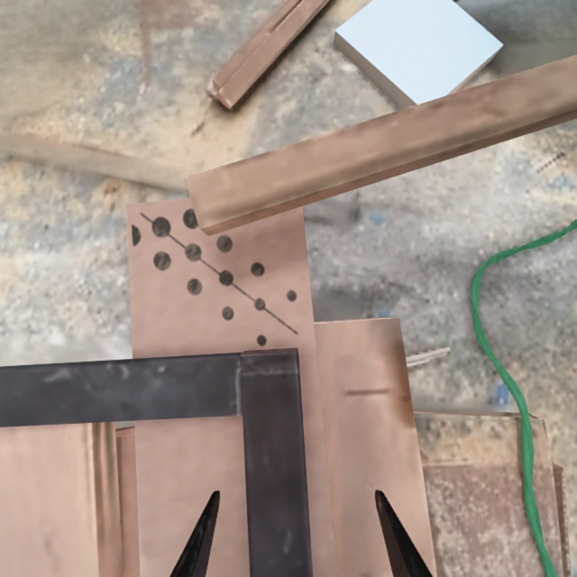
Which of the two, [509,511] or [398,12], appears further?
[398,12]

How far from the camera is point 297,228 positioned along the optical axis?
15.3 cm

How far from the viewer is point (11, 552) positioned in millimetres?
140

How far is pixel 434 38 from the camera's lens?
25.3 cm

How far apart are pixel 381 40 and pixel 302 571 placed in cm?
44.7

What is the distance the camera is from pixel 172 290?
0.498 feet

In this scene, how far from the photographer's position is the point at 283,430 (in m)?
0.132

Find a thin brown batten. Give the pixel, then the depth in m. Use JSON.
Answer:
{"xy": [263, 181], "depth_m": 0.107}

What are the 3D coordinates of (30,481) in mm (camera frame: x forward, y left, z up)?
(142, 156, -116)

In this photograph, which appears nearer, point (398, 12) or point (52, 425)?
point (52, 425)

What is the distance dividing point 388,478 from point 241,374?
133 mm

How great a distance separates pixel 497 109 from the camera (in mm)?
109

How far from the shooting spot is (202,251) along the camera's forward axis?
0.503 feet

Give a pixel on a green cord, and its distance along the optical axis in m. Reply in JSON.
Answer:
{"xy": [528, 461], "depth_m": 0.194}

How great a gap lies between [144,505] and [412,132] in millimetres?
250

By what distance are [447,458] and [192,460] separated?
0.205 meters

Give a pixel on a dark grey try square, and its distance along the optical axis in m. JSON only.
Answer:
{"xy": [276, 437], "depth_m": 0.131}

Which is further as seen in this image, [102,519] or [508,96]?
[102,519]

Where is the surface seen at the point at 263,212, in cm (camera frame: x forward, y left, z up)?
(11.0, 1.2, 3.5)

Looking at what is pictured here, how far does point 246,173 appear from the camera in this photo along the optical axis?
0.107m
